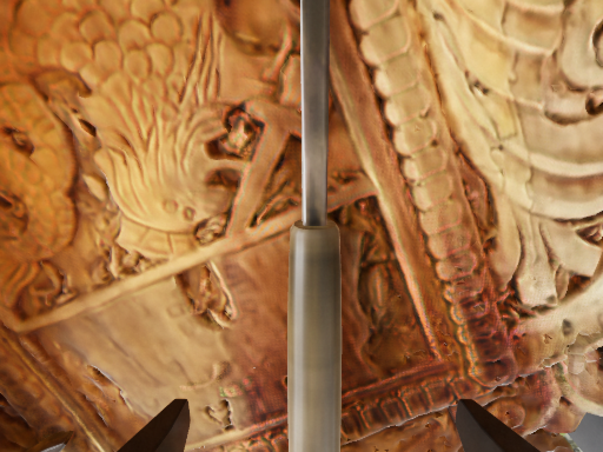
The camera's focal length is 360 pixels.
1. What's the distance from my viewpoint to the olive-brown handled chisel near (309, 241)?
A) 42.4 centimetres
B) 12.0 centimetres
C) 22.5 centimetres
B) 12.0 centimetres
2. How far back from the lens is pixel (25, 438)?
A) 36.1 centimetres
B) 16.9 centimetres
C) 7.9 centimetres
B) 16.9 centimetres
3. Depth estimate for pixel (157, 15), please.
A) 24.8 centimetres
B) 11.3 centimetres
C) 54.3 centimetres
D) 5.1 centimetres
B) 11.3 centimetres
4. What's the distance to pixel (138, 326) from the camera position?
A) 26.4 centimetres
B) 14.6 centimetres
B) 14.6 centimetres
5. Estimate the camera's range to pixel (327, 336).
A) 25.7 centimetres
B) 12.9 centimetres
B) 12.9 centimetres
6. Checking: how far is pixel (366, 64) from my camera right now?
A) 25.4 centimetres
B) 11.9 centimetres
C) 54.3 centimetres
B) 11.9 centimetres
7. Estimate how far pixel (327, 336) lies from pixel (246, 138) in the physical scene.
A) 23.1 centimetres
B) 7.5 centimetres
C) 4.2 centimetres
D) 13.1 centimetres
B) 7.5 centimetres
